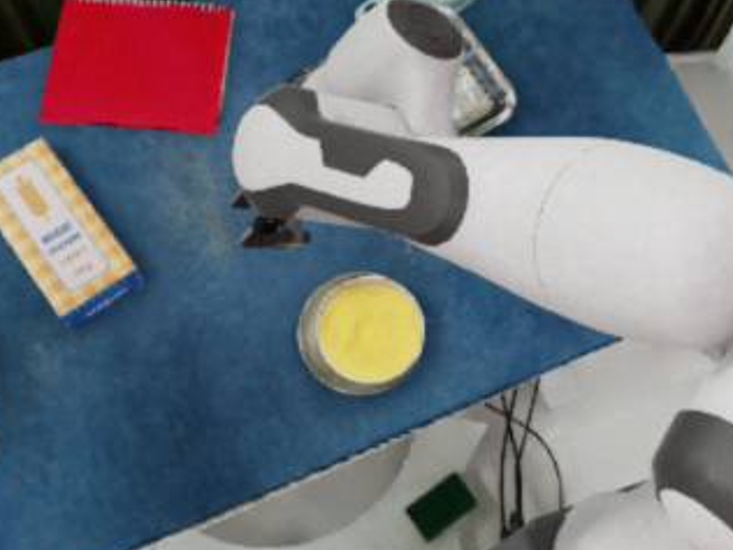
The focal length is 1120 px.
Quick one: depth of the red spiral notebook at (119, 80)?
About 137.3 centimeters.

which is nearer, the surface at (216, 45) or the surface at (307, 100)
The surface at (307, 100).

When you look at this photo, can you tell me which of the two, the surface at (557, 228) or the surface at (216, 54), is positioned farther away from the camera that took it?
The surface at (216, 54).

